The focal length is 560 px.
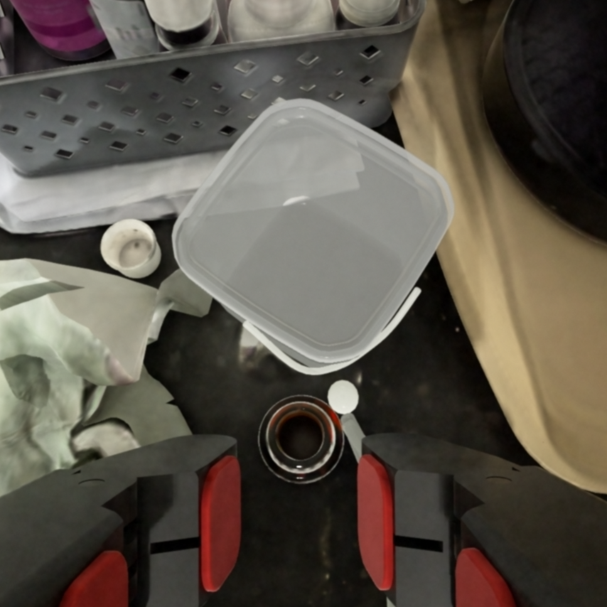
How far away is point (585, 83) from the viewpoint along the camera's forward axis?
25.4 cm

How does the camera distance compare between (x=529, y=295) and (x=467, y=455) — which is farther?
(x=529, y=295)

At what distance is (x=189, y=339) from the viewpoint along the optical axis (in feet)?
0.85

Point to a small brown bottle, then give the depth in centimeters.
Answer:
(309, 449), 24.3 centimeters

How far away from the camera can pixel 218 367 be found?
0.26 meters

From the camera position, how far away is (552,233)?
0.27 m

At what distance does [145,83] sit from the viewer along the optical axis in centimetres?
22.4

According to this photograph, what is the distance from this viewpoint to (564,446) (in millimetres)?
226

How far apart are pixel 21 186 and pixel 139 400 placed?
0.13m

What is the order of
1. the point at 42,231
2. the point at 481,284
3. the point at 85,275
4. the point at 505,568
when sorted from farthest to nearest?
1. the point at 42,231
2. the point at 481,284
3. the point at 85,275
4. the point at 505,568

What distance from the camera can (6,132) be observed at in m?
0.24

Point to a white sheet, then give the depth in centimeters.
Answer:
(191, 169), 27.4 centimeters

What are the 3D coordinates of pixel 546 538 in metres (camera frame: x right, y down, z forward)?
(0.043, 0.042, 0.100)

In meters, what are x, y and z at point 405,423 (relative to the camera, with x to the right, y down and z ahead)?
(0.045, 0.053, 0.249)

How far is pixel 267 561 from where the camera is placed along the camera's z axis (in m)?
0.23

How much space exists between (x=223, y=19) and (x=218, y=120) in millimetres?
80

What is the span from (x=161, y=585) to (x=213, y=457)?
3.5 centimetres

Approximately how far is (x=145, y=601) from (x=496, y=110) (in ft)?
0.82

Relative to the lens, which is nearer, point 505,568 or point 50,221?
point 505,568

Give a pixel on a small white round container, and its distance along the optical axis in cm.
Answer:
(130, 239), 27.1 cm
